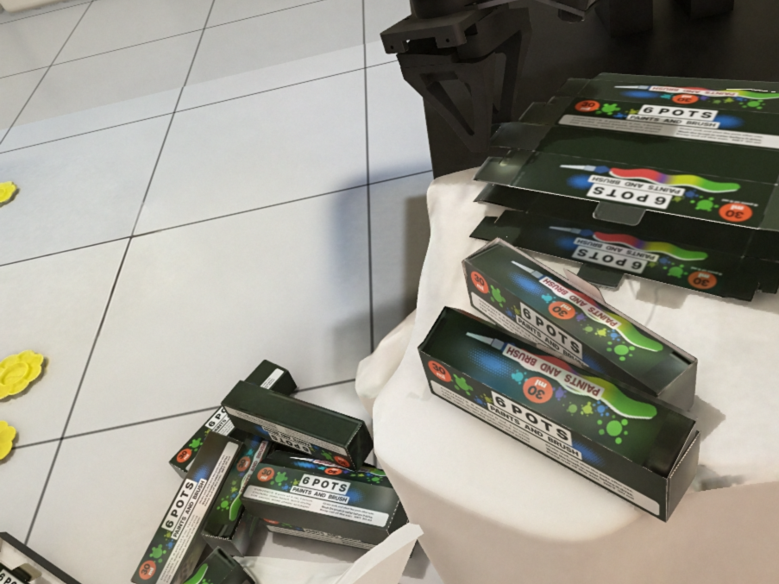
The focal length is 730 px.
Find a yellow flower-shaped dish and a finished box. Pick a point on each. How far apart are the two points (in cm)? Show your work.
Yellow flower-shaped dish: at (24, 369), depth ~ 102.3 cm
Finished box: at (551, 392), depth ~ 38.9 cm
Difference across the image ~ 64.2 cm
Depth difference = 102.3 - 38.9 = 63.4 cm
Straight-line distance = sqrt(difference across the image**2 + depth difference**2) = sqrt(64.2**2 + 63.4**2) = 90.2 cm
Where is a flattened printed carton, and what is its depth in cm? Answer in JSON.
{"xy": [665, 145], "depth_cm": 48.6}
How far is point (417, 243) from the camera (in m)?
1.05
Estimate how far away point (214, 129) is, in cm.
141.3
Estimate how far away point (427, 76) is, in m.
0.51
